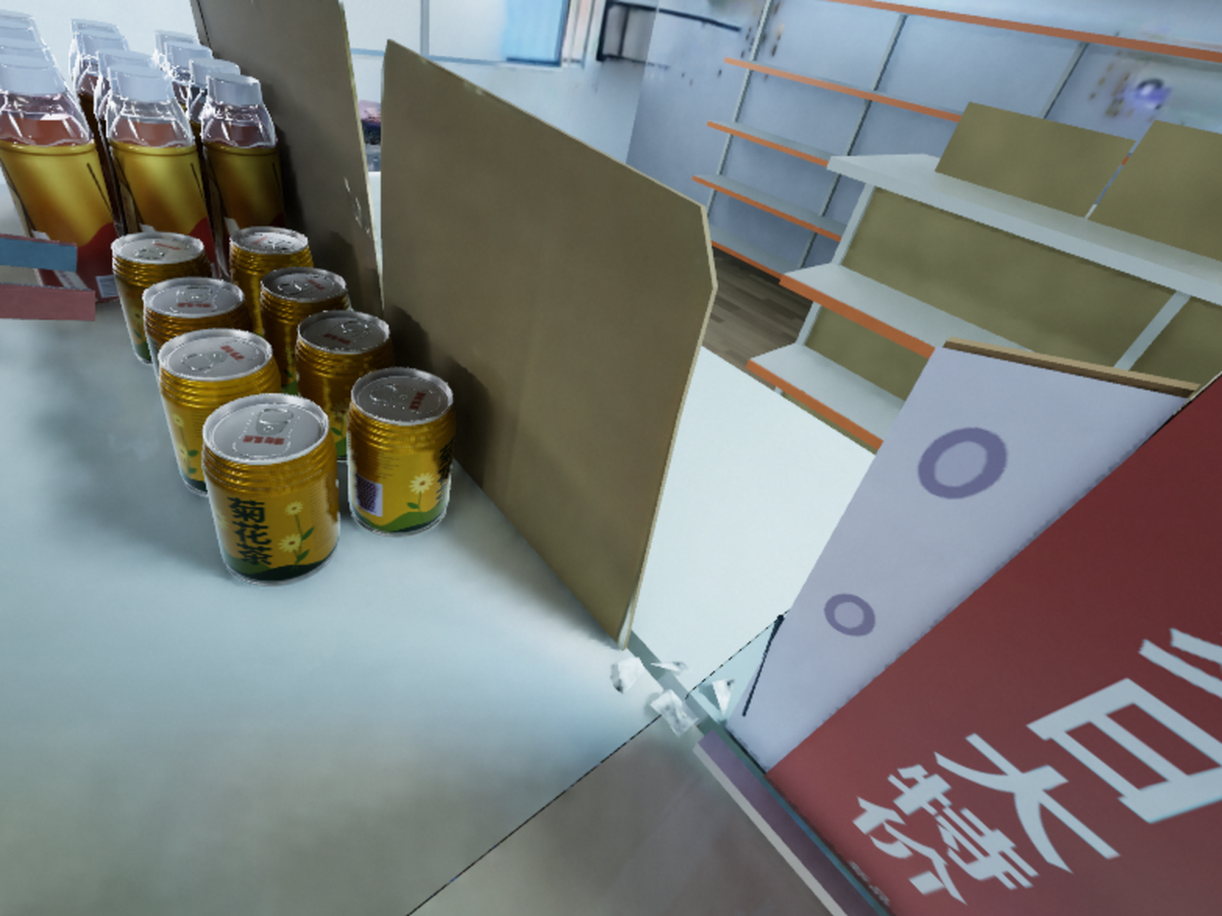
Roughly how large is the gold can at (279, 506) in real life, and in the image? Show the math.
Real size ~ 10.7 cm
Endpoints: (255, 394), (296, 582)
Size in pixels = sqrt((296 - 255)**2 + (582 - 394)**2) = 192 px
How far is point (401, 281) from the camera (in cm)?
44.1
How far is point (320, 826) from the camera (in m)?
0.245
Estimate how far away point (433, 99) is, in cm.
34.8
